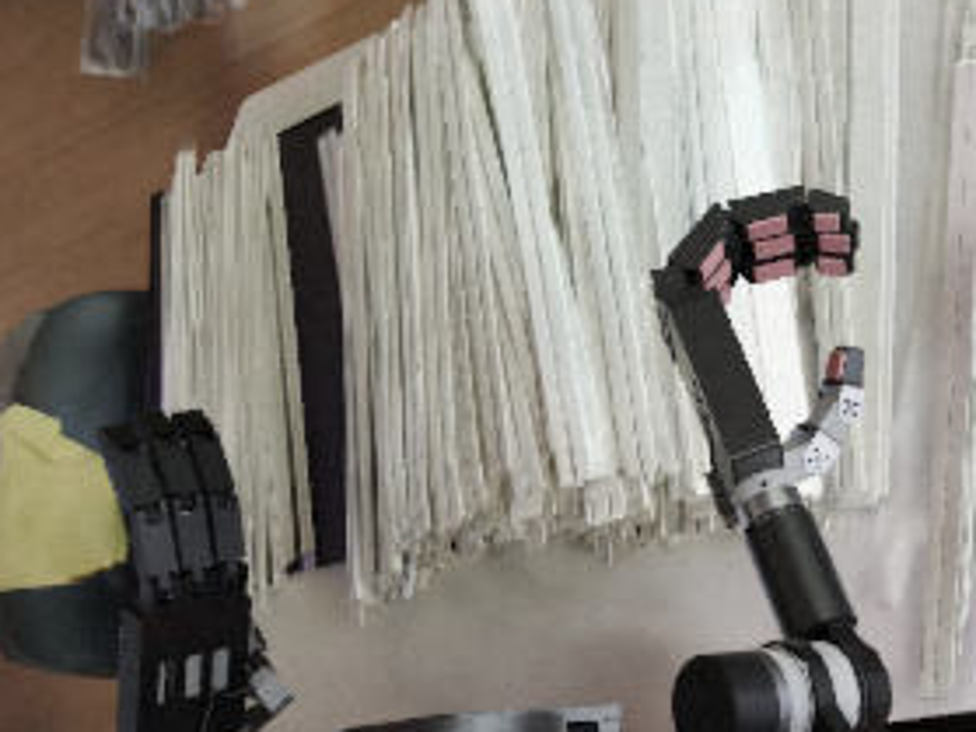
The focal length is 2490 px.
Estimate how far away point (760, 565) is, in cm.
168.0
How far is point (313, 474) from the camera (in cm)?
261.3
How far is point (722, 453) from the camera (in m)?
1.713
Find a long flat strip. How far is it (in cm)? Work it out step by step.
Position in the image: (967, 239)
Edges: (934, 699), (973, 59)
Size in the image = √((973 - 934)² + (699 - 59)²) = 641 px
True size ≈ 50.4 cm
Depth = focal length · true size / size in the image = 2490 · 50.4 / 641 = 195.8 cm
